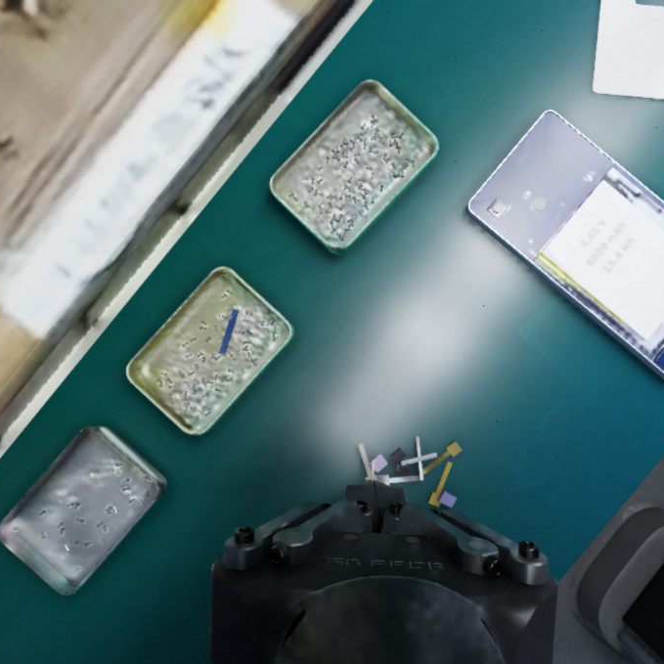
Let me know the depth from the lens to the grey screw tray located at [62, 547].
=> ~26 centimetres
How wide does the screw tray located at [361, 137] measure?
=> ~6 centimetres
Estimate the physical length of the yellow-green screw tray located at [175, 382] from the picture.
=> ~9 centimetres
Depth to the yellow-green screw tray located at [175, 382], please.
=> ~26 centimetres
